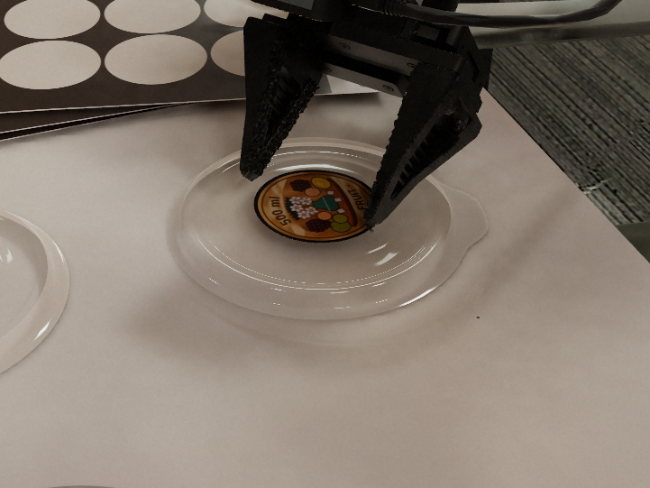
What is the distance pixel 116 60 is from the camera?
2.434ft

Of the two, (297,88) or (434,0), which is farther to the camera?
(297,88)

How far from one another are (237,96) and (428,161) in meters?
0.15

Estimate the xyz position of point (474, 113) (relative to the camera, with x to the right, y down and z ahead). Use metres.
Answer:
(0.074, -0.065, 0.609)

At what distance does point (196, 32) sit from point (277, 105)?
155mm

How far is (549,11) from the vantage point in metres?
0.97

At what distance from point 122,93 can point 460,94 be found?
0.739 ft

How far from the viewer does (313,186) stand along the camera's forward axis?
0.63 metres

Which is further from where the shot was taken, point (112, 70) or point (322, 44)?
point (112, 70)

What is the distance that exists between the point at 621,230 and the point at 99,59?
52.8 centimetres

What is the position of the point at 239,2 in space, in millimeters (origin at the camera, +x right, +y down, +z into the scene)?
(-57, -162, 811)

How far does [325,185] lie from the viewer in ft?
2.07

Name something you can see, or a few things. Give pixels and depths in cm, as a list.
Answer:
- clear plastic container lid [327, 283]: 57.3 cm

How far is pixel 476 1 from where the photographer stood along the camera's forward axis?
3.655 feet

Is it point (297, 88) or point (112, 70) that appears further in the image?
point (112, 70)

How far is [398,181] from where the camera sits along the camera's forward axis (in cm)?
60.1

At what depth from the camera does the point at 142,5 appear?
80.4 centimetres

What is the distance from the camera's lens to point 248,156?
61.9cm
